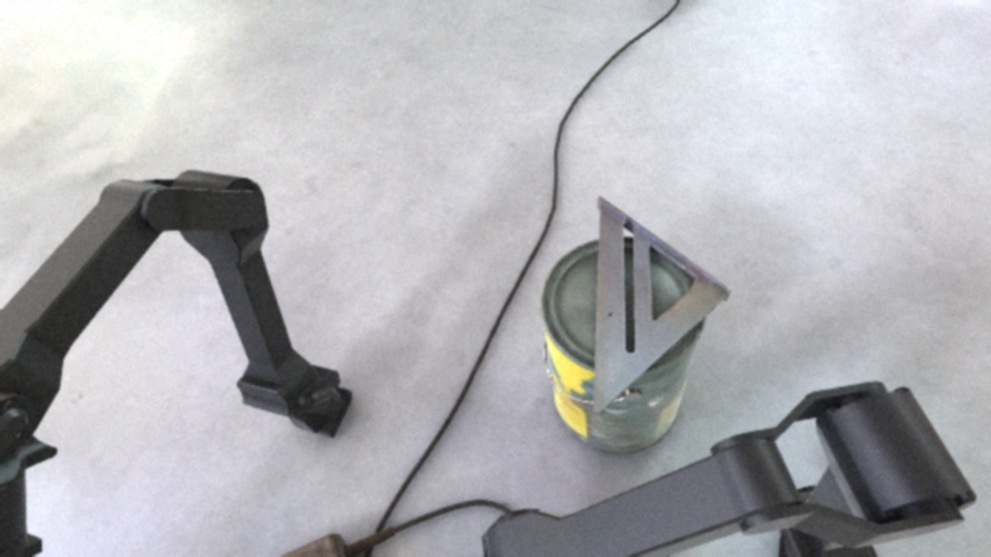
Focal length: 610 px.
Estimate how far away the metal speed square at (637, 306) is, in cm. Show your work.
Actual span ≈ 11.1 cm
Edge pixels: (596, 305), (713, 308)
Span in the image = √((713 - 596)² + (308 - 305)²) = 117 px
Distance from the camera = focal length · actual span / span in the image = 610 · 11.1 / 117 = 57.9 cm
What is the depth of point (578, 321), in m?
0.611
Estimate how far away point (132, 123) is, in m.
1.287
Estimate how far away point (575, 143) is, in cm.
107.3
